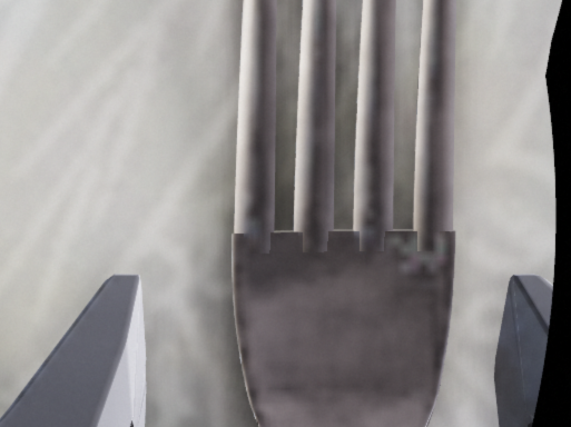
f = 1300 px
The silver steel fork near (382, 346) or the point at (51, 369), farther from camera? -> the silver steel fork near (382, 346)
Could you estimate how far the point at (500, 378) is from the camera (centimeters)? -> 13.3 centimeters
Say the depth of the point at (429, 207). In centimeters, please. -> 14.0 centimeters
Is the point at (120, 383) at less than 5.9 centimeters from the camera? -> no
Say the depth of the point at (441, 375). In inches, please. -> 5.6 inches
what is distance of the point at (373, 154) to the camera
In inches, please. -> 5.5 inches
